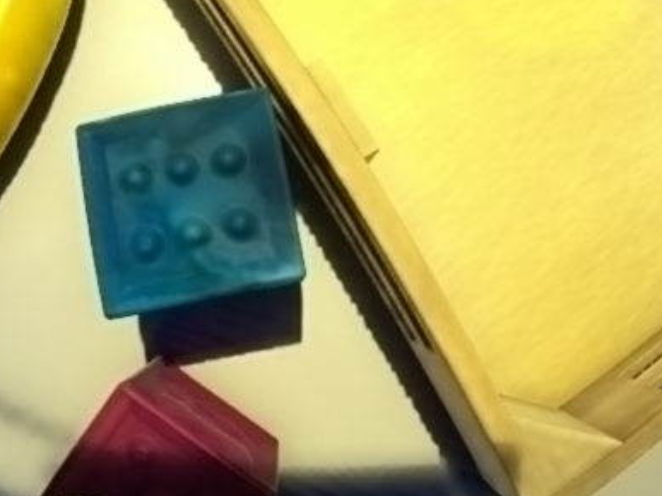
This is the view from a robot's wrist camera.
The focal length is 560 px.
What's the actual width across the blue toy block located at (151, 183) (m)? Return JSON.
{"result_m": 0.054}
Of the two, the wooden box located at (616, 158) and the magenta toy block located at (190, 442), which one is farther back? Return JSON.
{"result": "wooden box"}
